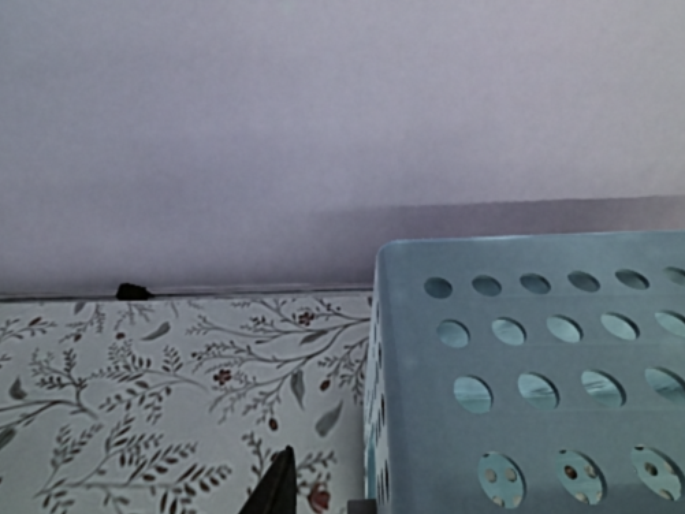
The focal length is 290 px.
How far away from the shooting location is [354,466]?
0.22 m

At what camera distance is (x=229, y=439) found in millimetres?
233

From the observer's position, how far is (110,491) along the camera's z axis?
0.21 metres

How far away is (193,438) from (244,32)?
0.29 meters

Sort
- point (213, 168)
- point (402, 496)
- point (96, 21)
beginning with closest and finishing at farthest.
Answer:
point (402, 496)
point (96, 21)
point (213, 168)

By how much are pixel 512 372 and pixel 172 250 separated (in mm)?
316

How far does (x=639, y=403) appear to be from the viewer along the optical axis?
0.06m

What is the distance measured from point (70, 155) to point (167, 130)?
0.270 ft

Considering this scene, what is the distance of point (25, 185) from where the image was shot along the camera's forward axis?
235mm

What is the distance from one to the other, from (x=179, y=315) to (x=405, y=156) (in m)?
0.28

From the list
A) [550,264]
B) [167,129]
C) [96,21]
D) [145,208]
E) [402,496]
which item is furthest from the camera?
[145,208]

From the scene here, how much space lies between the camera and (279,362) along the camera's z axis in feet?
0.90

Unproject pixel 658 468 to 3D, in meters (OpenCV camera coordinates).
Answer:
(0.233, 0.156, 0.209)

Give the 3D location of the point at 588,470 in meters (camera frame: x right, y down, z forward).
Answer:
(0.184, 0.160, 0.212)

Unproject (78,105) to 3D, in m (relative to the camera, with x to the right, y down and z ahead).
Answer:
(-0.173, -0.099, 0.189)

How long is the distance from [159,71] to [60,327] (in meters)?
0.29

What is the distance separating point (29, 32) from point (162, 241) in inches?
6.57

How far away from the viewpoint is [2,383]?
26.9 centimetres

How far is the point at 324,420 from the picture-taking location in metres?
0.24

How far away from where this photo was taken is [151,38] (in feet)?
0.53

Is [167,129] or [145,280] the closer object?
[167,129]

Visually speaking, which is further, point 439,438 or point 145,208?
point 145,208
